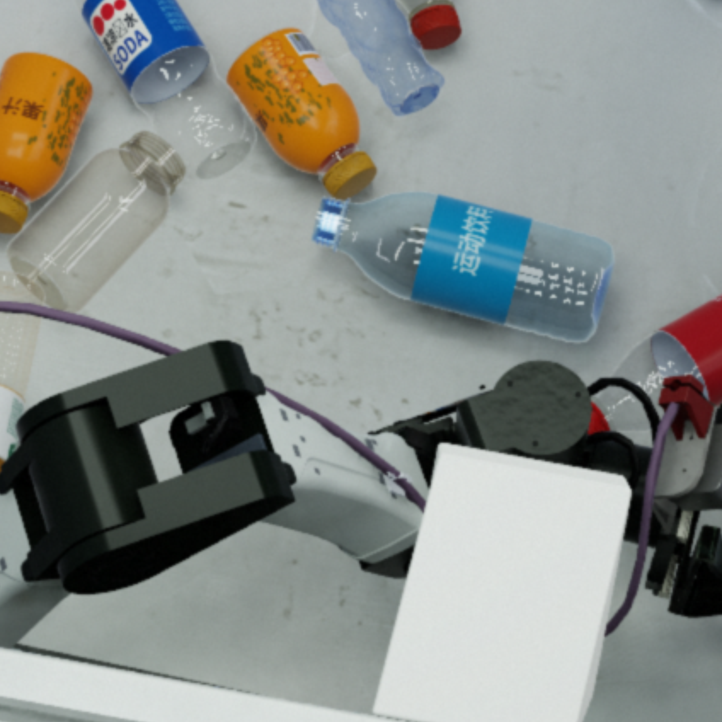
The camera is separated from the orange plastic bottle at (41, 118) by 178 cm.
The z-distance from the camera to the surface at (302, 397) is 178 cm.
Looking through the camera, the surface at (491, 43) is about 190 cm away.
